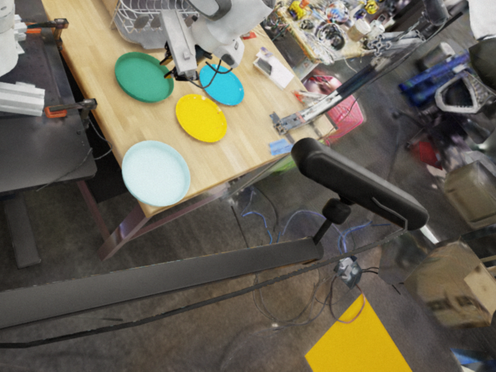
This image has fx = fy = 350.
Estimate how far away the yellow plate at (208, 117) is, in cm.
109.3
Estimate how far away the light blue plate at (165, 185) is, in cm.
89.9
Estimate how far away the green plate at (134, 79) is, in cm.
102.2
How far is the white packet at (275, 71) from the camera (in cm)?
138.4
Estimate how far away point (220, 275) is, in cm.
31.8
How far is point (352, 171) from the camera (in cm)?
33.6
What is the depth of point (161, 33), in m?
1.169
